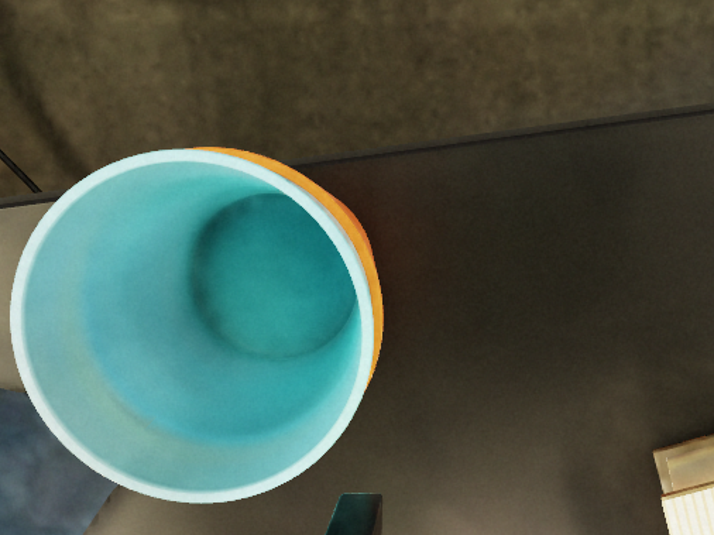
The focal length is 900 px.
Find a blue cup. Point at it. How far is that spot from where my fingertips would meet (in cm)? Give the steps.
Where the fingertips would meet: at (624, 515), depth ≈ 16.9 cm
Blue cup: at (239, 283), depth ≈ 27.4 cm
Ahead = object depth - fingertip depth = 27.4 - 16.9 = 10.5 cm
Right of the fingertips ≈ -10.2 cm
Down from the fingertips ≈ -4.5 cm
Distance = √(ahead² + right² + down²) = √(10.5² + (-10.2)² + (-4.5)²) = 15.3 cm
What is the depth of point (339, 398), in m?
0.212
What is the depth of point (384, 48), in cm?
99.2
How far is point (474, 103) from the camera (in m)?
1.003
